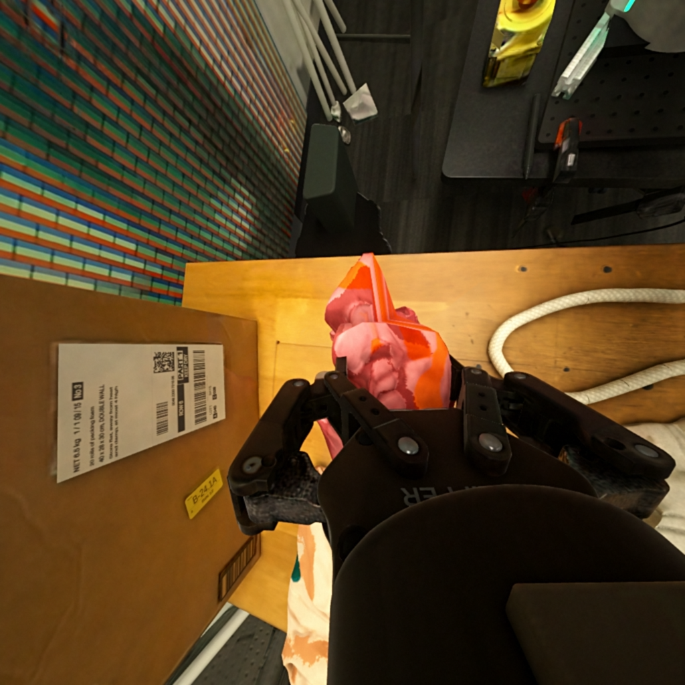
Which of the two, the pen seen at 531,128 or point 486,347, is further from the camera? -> the pen seen at 531,128
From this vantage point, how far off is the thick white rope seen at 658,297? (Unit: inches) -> 9.1in
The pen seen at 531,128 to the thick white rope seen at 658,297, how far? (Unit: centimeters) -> 33.7cm
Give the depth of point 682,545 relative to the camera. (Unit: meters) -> 0.196m
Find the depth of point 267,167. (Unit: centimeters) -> 96.0cm
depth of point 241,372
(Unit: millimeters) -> 349mm
